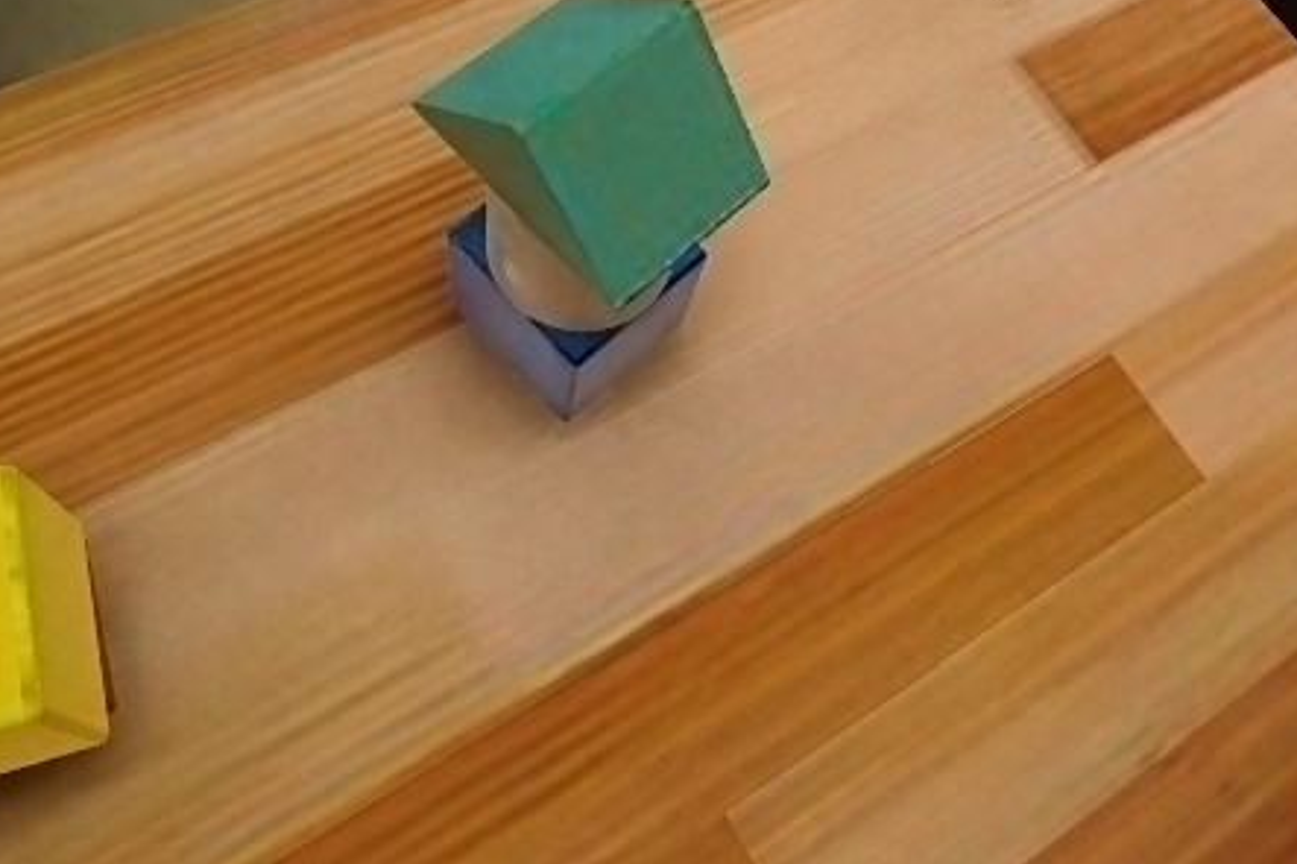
Question: Which is nearer to us in this shot, the blue cube located at x=540, y=364 or the green block located at x=622, y=168?
Answer: green block

Question: Is the green block located at x=622, y=168 small enough across to fit a 6 centimetres opening?
Answer: yes

